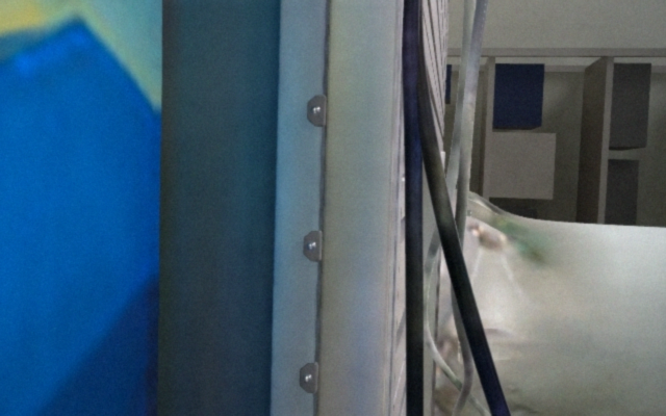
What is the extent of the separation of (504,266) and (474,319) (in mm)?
205

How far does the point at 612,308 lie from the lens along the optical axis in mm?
380

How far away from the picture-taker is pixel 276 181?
0.645ft

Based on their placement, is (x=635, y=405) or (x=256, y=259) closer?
(x=256, y=259)

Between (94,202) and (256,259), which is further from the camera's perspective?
(256,259)

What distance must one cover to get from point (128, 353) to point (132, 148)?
0.058m

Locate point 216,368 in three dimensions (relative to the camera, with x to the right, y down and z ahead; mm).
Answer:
(-36, 50, 207)

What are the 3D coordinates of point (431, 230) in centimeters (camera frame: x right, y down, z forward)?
(5.3, 1.2, 35.4)

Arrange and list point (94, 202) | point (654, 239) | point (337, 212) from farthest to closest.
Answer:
1. point (654, 239)
2. point (337, 212)
3. point (94, 202)

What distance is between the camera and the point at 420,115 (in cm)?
19.8

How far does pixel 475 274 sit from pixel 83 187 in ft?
0.864

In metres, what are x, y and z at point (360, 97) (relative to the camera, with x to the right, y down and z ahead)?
(0.008, -0.032, 0.192)

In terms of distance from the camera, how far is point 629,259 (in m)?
0.394

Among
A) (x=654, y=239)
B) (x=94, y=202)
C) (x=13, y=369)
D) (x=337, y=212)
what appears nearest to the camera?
(x=13, y=369)

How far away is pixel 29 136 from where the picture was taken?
0.462 feet

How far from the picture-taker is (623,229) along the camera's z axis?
1.393ft

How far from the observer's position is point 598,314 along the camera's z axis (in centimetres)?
37.9

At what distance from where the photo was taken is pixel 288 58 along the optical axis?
0.193m

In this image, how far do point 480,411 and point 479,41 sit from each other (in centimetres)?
18.9

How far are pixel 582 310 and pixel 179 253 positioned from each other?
0.263 metres

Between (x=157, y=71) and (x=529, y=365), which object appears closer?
(x=157, y=71)

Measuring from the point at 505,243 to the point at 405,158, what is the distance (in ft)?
0.723

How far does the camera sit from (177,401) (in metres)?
0.210
